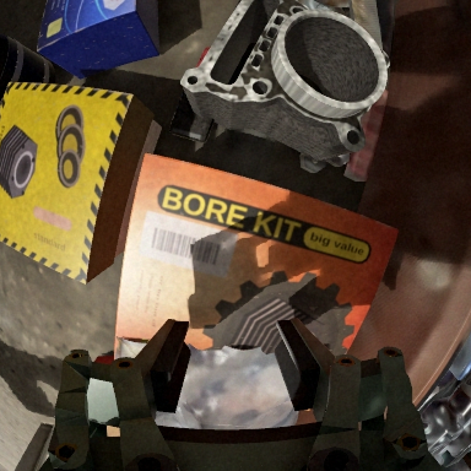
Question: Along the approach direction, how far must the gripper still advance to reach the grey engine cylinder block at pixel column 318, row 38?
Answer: 0.8 cm

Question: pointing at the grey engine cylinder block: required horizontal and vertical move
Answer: right: 6.1 cm / up: 19.4 cm

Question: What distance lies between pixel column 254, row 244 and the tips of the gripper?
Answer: 5.3 cm

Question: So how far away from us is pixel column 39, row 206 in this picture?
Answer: 13.2 cm

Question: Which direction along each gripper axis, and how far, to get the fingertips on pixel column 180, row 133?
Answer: left: 4.1 cm / up: 13.7 cm / forward: 6.8 cm

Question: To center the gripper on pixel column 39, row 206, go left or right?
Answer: left

